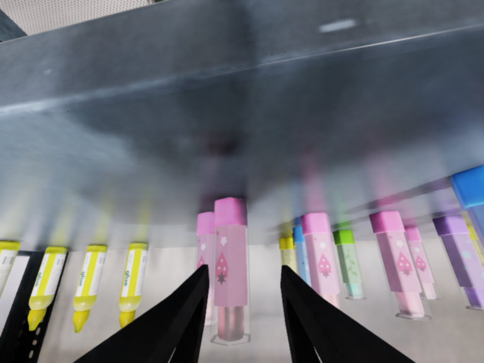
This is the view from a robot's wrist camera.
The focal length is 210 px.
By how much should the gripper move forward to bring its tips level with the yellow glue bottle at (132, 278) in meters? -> The fingertips would come level with the yellow glue bottle at (132, 278) after a forward move of 0.155 metres.
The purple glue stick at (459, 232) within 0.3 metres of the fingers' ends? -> yes
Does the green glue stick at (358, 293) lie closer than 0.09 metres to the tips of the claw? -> no
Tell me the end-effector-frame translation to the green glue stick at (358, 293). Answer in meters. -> In the gripper's frame, the offset from the fingertips to the green glue stick at (358, 293) is 0.125 metres right, 0.107 metres down and 0.090 metres forward.
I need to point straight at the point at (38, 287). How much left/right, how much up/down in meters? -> In the plane at right angles to the fingers, the tool must move to align with the point at (38, 287) by 0.328 metres left and 0.182 metres down.
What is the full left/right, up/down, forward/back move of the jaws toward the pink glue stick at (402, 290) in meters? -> In the tool frame, the pink glue stick at (402, 290) is offset from the fingertips by 0.112 metres right, 0.039 metres down and 0.028 metres forward.
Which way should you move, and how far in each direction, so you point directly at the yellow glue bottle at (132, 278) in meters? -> The in-plane displacement between the gripper axis and the yellow glue bottle at (132, 278) amounts to 0.164 metres left and 0.150 metres down.
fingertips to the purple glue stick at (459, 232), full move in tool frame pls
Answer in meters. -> In the tool frame, the offset from the fingertips to the purple glue stick at (459, 232) is 0.189 metres right, 0.019 metres down and 0.073 metres forward.
